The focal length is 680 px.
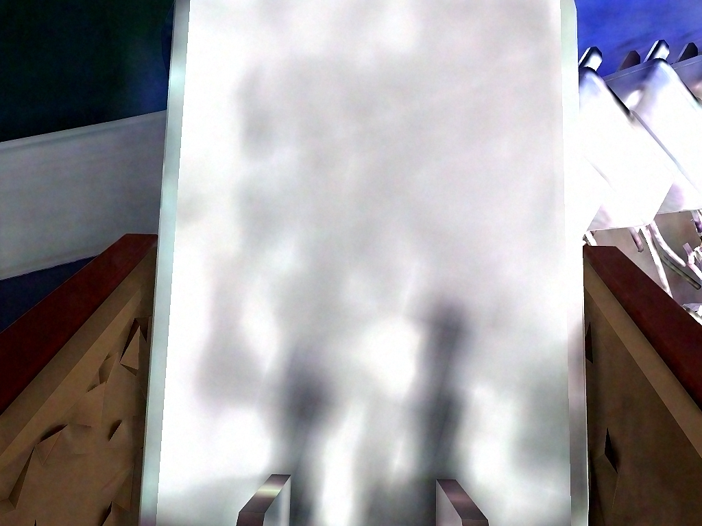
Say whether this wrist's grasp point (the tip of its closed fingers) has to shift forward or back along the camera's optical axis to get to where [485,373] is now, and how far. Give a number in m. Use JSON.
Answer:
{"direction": "back", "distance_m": 0.017}

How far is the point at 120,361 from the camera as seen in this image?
0.174 ft

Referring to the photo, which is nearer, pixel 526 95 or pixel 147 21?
pixel 526 95

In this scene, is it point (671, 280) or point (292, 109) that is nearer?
point (292, 109)

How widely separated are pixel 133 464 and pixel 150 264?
1.8cm

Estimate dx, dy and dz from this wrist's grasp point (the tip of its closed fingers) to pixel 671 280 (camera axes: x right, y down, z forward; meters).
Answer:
(0.154, 0.000, 0.260)

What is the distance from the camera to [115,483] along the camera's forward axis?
0.05 metres

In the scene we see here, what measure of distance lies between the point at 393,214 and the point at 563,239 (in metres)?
0.01

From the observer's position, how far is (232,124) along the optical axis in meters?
0.06

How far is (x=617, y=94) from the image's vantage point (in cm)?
23.6

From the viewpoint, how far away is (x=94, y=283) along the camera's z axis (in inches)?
2.22

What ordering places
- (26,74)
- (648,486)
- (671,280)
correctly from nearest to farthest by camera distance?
(648,486) < (26,74) < (671,280)

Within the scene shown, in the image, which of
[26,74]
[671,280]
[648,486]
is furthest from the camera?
[671,280]

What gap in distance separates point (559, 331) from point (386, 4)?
31 mm

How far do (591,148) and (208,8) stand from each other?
17.9 centimetres

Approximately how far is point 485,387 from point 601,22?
20.4cm

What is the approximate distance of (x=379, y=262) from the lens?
55 millimetres

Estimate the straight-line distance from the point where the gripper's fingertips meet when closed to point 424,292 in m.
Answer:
0.02

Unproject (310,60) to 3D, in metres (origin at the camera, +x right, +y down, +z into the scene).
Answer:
(-0.003, -0.017, 0.058)

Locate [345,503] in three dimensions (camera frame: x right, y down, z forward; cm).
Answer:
(0.0, 1.8, 5.3)

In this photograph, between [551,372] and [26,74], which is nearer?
[551,372]

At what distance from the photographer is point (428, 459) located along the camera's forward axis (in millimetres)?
53

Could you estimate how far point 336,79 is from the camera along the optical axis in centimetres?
5.8

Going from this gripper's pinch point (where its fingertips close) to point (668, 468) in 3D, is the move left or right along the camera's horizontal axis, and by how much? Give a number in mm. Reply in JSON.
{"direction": "right", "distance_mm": 17}

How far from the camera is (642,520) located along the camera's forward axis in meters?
0.04

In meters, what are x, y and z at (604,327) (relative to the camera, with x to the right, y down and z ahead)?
(0.020, 0.005, 0.053)

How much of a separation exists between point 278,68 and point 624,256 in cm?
3.6
